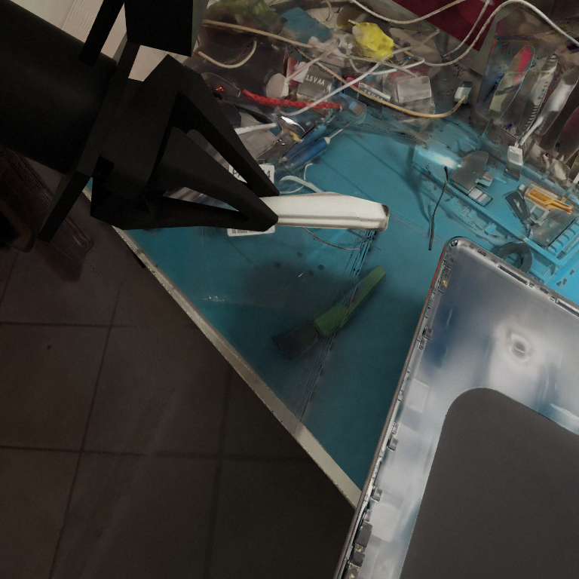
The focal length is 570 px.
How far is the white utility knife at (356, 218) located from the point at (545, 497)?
7.3 inches
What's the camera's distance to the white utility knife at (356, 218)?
11.5 inches
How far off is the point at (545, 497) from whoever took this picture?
12.3 inches
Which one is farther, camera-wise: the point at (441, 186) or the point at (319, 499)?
the point at (319, 499)
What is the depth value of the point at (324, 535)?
46.8 inches
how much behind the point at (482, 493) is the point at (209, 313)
6.4 inches
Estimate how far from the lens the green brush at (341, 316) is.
17.3 inches
